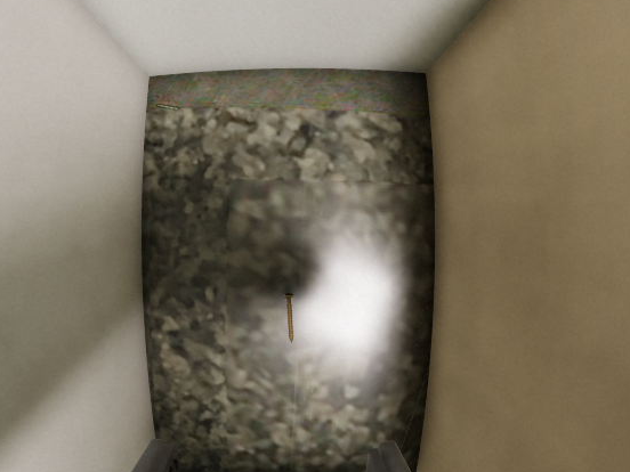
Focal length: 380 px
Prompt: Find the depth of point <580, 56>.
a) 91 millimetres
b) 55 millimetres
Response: a) 91 millimetres

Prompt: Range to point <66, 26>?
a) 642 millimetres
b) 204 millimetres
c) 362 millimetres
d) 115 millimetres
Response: d) 115 millimetres

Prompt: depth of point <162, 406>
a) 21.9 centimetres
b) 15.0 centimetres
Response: a) 21.9 centimetres

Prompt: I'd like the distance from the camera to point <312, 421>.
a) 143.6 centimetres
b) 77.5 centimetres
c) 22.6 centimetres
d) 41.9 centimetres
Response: c) 22.6 centimetres

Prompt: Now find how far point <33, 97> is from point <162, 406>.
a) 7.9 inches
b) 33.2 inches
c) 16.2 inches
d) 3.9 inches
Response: a) 7.9 inches

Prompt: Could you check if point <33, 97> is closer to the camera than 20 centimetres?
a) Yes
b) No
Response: a) Yes

